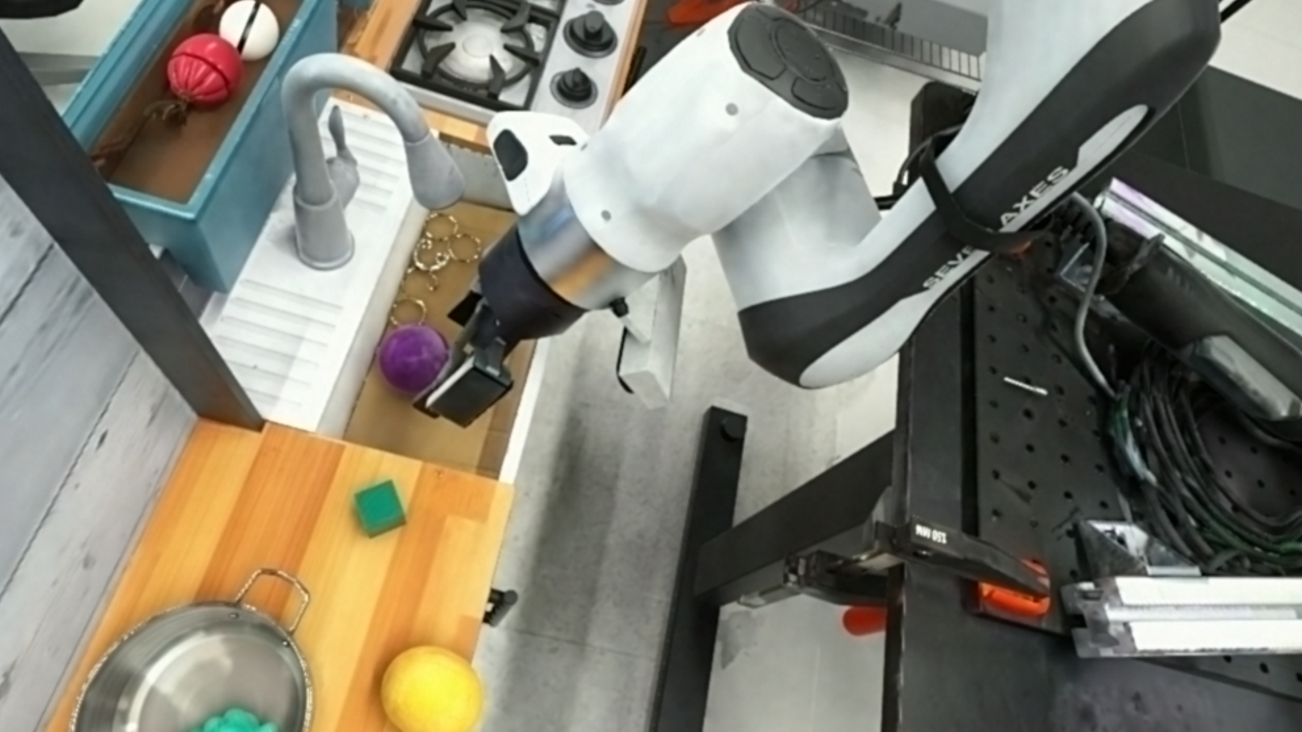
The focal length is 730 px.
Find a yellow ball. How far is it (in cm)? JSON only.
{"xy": [452, 687], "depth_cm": 46.4}
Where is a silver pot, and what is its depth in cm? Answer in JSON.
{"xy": [147, 687], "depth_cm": 48.3}
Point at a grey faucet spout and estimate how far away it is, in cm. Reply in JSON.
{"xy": [432, 192], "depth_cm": 51.4}
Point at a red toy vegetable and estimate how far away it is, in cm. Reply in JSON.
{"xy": [196, 67], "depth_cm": 49.4}
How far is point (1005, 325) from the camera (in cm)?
51.5
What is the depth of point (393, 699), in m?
0.465
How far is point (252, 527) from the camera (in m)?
0.536
